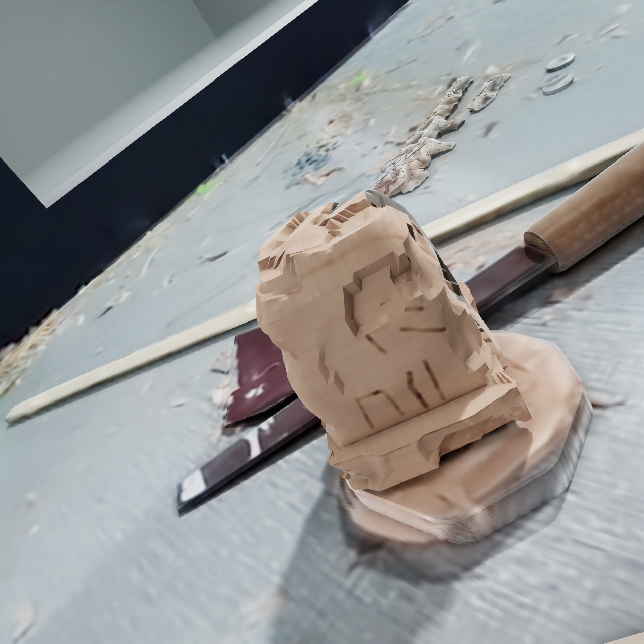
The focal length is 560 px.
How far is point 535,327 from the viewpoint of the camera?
0.774 feet

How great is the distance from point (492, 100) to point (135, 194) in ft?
1.66

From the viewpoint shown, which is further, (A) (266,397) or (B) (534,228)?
(A) (266,397)

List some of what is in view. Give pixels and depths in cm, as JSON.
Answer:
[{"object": "tan carved block", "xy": [364, 375], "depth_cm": 17.4}, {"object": "long chisel", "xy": [611, 215], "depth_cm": 23.8}, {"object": "long pale stick", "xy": [530, 192], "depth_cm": 30.5}]

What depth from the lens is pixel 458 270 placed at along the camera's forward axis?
0.30 m

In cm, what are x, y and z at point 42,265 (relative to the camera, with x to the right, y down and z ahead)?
(-34.5, -6.9, 68.8)

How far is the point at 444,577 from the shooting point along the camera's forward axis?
17.4 centimetres

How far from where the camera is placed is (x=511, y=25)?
23.40 inches

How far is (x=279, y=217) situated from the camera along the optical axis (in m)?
0.52

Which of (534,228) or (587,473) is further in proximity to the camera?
(534,228)

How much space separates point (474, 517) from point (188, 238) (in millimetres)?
528

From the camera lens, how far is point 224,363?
360 mm

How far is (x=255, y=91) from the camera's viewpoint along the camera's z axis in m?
0.89

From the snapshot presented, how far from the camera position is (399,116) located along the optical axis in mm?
562

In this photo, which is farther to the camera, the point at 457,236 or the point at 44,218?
the point at 44,218

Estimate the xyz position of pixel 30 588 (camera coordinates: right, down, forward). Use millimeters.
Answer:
(-150, 137, 286)

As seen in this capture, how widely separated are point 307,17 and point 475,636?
1.00 m

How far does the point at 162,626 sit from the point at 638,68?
42.0 cm
